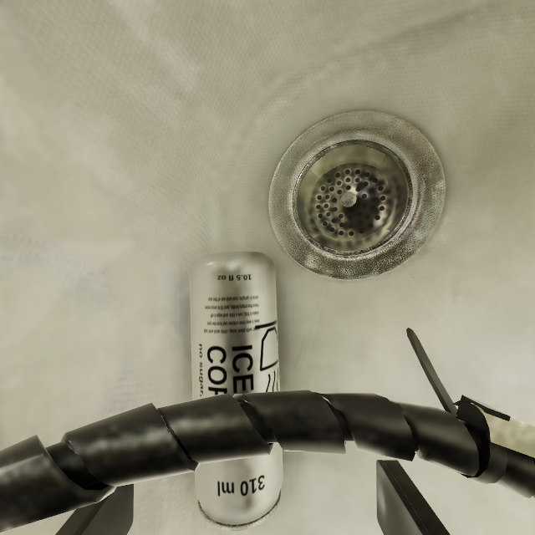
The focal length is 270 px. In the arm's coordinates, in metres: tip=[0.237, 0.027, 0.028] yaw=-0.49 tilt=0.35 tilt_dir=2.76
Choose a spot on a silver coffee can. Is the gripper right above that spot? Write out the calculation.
Silver coffee can: at (228, 364)
Where the gripper would land: (307, 377)
Offset right in the picture ≈ -0.033 m
Offset up in the picture ≈ 0.024 m
Picture right, in the arm's axes = (cos(yaw), sin(yaw)) = (cos(-0.49), sin(-0.49)) = (0.882, -0.471)
Picture up, in the arm's axes = (-sin(yaw), cos(yaw)) = (0.471, 0.882)
Move = offset right × picture right + offset up × picture up = -0.033 × (0.882, -0.471) + 0.024 × (0.471, 0.882) = (-0.018, 0.037) m
Goal = tip + move = (0.237, 0.027) + (-0.018, 0.037) = (0.219, 0.064) m
Length of the move = √((-0.018)² + 0.037²) = 0.041 m
Lined up (within 0.02 m)? 0.041 ≥ 0.02, so no
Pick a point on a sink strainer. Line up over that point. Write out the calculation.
Sink strainer: at (348, 208)
Where the gripper would land: (307, 377)
Offset right in the picture ≈ 0.028 m
Offset up in the picture ≈ 0.125 m
Picture right, in the arm's axes = (cos(yaw), sin(yaw)) = (cos(-0.49), sin(-0.49)) = (0.882, -0.471)
Picture up, in the arm's axes = (-sin(yaw), cos(yaw)) = (0.471, 0.882)
Move = offset right × picture right + offset up × picture up = 0.028 × (0.882, -0.471) + 0.125 × (0.471, 0.882) = (0.084, 0.097) m
Goal = tip + move = (0.237, 0.027) + (0.084, 0.097) = (0.321, 0.124) m
Length of the move = √(0.084² + 0.097²) = 0.128 m
Lined up to begin with (within 0.02 m)? 0.128 ≥ 0.02, so no
